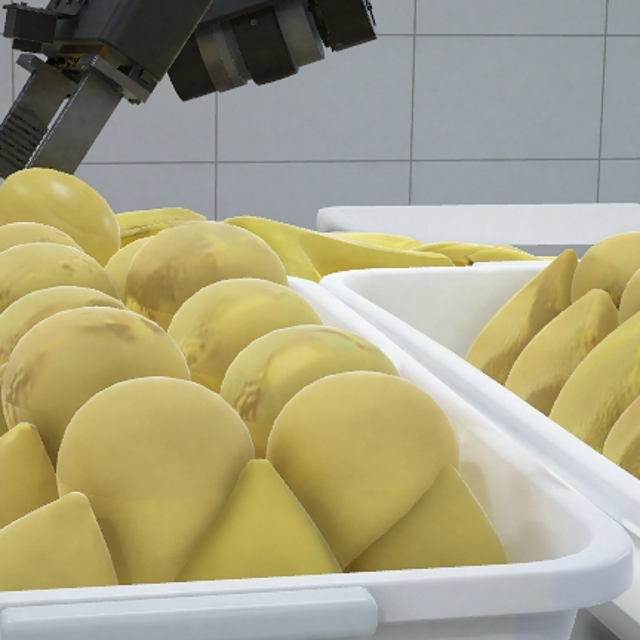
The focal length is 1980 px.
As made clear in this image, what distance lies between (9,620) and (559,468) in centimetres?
23.1

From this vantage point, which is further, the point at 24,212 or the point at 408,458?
the point at 24,212

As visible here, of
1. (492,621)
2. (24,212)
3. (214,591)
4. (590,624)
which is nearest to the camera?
(214,591)

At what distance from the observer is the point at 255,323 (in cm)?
68.6

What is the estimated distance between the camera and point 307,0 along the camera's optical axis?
150.7 cm

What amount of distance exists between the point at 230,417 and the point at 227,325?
0.392ft

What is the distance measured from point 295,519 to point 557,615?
78 mm

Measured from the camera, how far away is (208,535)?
55.9cm

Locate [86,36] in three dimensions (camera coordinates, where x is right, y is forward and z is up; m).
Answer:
(-0.128, 1.088, 0.155)

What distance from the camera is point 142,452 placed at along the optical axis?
550mm

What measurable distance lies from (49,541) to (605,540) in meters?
0.152

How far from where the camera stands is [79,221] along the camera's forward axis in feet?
3.319

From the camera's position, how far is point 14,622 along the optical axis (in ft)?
1.565

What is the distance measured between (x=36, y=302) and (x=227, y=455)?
14.9 cm

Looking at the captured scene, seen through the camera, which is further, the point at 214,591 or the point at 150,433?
the point at 150,433

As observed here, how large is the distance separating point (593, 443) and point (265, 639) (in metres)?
0.321

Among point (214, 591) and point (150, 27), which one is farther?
point (150, 27)

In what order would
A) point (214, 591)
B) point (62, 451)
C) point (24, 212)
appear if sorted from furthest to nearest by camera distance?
point (24, 212) > point (62, 451) > point (214, 591)

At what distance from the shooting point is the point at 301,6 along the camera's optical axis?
57.20 inches

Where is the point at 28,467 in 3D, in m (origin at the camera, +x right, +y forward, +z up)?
(-0.088, 0.601, -0.045)

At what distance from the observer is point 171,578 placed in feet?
1.851

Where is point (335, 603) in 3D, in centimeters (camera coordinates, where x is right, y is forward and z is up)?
(0.4, 49.7, -7.1)

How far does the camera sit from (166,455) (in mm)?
550
